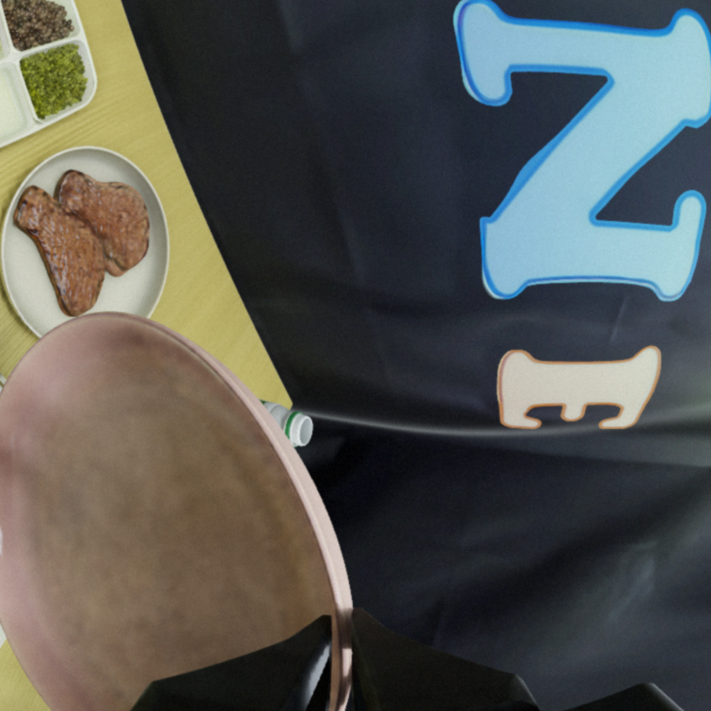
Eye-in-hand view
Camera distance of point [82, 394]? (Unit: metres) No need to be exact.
About 0.16 metres
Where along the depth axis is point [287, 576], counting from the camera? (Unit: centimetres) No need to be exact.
About 12 centimetres
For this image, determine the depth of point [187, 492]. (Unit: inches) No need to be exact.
About 5 inches
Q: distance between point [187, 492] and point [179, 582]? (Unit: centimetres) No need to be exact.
About 4 centimetres
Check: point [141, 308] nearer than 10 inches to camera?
Nope
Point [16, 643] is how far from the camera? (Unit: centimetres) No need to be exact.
About 12 centimetres
